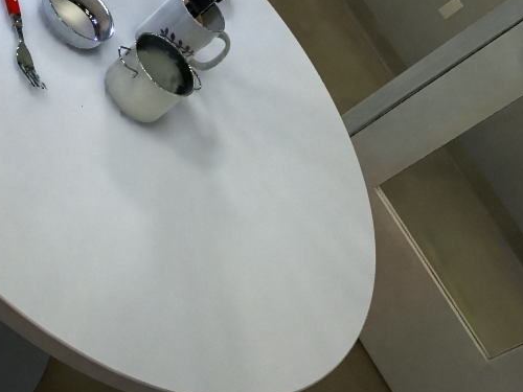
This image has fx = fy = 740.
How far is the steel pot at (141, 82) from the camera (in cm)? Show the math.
Actual span ~ 9.1 cm
Edges: (127, 48), (169, 108)
Apparent span = sqrt((169 - 127)**2 + (108 - 48)**2) = 73 px
Depth = focal length * actual span / apparent span = 740 * 9.1 / 73 = 92.2 cm
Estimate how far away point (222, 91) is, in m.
1.12
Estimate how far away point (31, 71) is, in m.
0.83
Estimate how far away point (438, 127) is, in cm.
214.5
